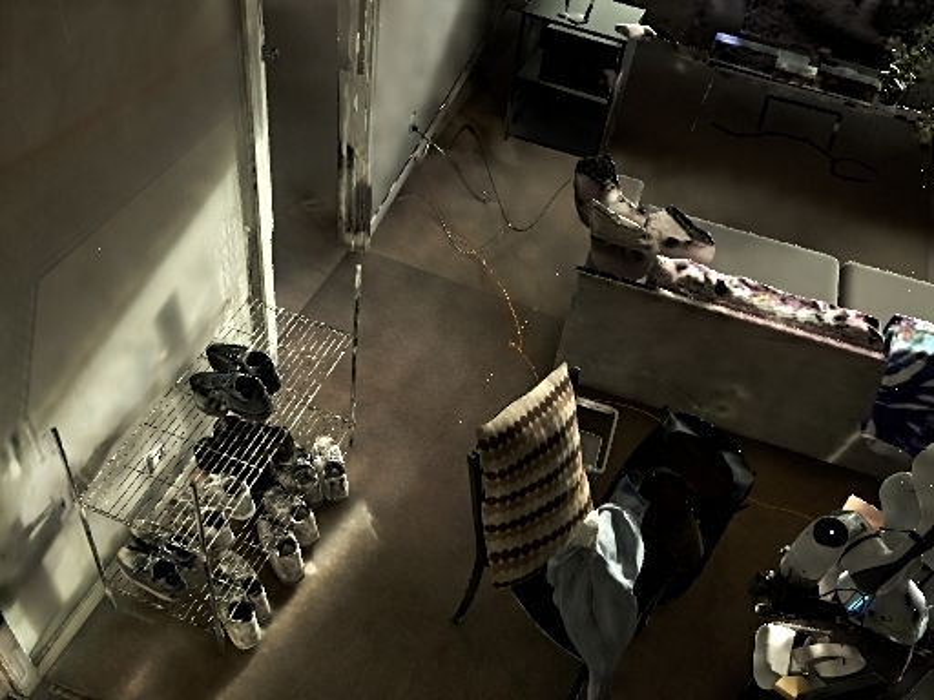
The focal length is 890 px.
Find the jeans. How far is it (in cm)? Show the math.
Position in the image: (590, 600)
Opposite edges: (545, 578), (632, 587)
Apparent span = √((632 − 545)² + (587 − 578)²) = 87 px
Real span ≈ 23.9 cm
Distance from the camera = focal length × real span ÷ apparent span = 890 × 23.9 ÷ 87 = 244.5 cm
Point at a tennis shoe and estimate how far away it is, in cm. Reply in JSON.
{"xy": [283, 562], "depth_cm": 289.6}
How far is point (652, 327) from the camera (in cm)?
313.4
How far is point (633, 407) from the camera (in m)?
3.680
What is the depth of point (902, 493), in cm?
202.7
